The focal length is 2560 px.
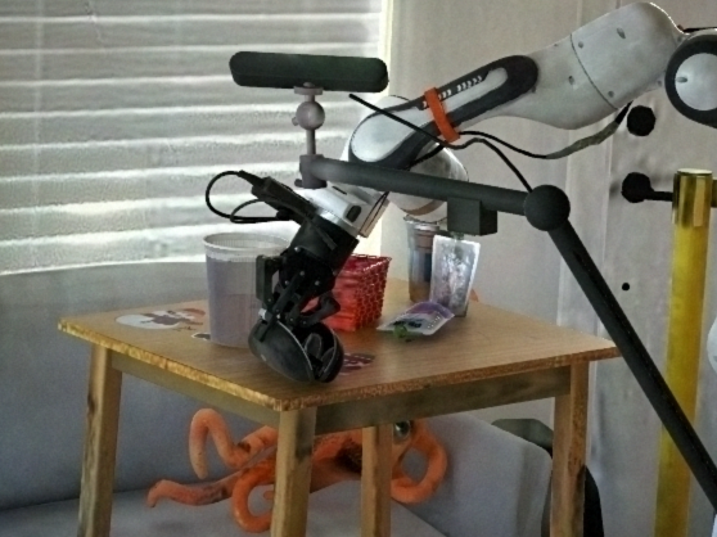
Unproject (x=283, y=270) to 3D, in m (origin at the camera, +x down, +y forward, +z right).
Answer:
(0.002, 3.255, -0.095)

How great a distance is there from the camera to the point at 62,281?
14.750 feet

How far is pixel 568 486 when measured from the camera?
3570 millimetres

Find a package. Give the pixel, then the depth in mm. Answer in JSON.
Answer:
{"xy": [455, 264], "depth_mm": 3672}

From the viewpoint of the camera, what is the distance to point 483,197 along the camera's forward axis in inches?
104.43

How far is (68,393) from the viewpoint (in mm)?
4477

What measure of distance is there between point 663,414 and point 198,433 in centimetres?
181.7

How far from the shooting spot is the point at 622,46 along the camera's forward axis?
3079 millimetres

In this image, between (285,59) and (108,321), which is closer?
(285,59)

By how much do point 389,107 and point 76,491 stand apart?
1573 mm

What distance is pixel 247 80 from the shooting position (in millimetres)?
2822

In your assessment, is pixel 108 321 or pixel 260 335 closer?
pixel 260 335

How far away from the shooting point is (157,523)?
4.439m

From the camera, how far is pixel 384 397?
332.5 centimetres

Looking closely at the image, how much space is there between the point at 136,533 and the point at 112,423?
33.68 inches

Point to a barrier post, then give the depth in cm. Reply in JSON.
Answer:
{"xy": [685, 312], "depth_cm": 481.2}

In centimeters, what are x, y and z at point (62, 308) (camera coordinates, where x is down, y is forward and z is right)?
(7.1, 447.6, -51.7)

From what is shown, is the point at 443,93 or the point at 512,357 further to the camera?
the point at 512,357

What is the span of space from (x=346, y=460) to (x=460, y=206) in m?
1.835
